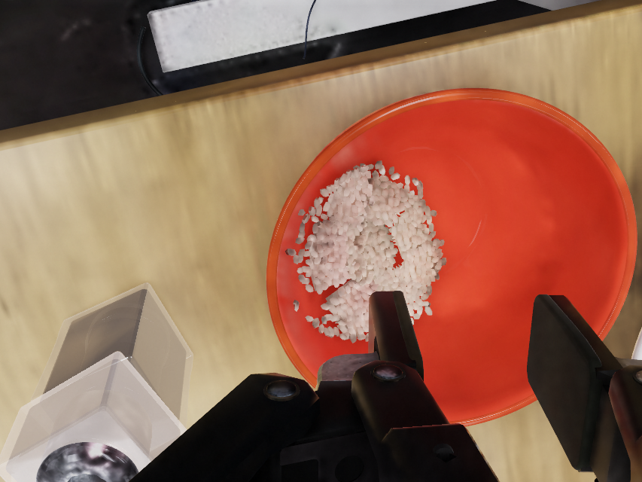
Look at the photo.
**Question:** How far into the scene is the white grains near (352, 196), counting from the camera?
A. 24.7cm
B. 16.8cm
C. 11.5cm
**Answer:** A

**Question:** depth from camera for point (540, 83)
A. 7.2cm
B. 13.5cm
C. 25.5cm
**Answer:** C

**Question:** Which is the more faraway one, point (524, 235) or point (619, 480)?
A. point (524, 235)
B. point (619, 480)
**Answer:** A

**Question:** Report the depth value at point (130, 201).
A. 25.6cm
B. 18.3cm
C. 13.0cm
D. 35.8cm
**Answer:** A

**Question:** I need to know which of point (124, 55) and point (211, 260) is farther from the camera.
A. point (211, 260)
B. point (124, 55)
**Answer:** B

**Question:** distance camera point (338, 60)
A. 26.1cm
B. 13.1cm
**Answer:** A

